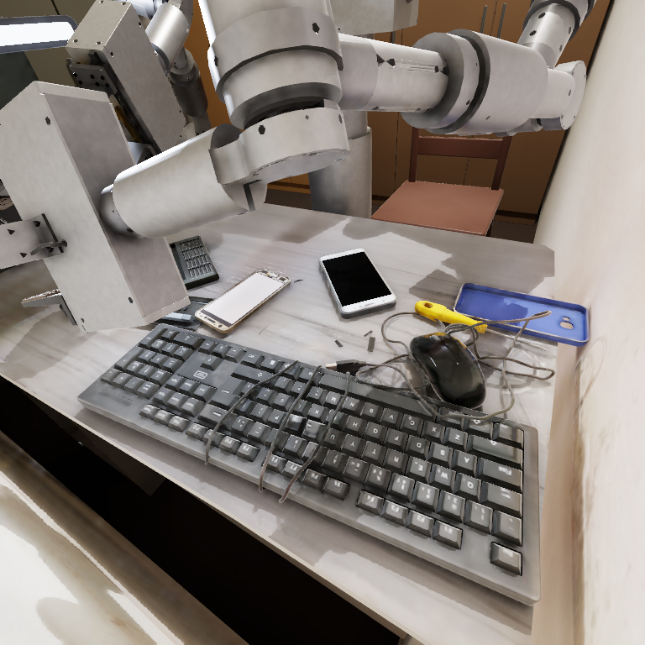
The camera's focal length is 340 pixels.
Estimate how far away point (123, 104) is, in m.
0.41
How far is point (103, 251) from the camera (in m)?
0.22
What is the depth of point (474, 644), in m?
0.21
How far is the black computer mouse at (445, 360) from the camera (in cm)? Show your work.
Actual size ~ 9.3 cm
Opposite edges: (429, 334), (476, 408)
Apparent size = sqrt((476 - 429)**2 + (408 - 334)**2) = 88 px
Depth = focal length * actual size / apparent size = 340 * 9.3 / 88 = 35.9 cm
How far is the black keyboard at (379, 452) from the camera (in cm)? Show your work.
Actual size ~ 42.1 cm
Opposite edges: (130, 350), (539, 519)
Apparent size = sqrt((539 - 130)**2 + (519 - 350)**2) = 443 px
Depth = focal length * actual size / apparent size = 340 * 42.1 / 443 = 32.3 cm
